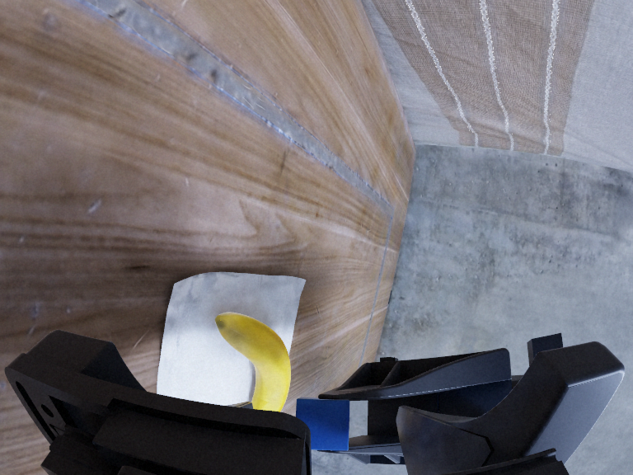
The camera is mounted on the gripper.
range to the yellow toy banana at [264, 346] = 248 millimetres
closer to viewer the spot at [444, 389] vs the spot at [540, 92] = the spot at [444, 389]
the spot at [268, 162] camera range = 270 millimetres
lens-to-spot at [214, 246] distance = 227 millimetres
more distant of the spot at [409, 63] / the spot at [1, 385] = the spot at [409, 63]
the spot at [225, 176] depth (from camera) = 224 millimetres
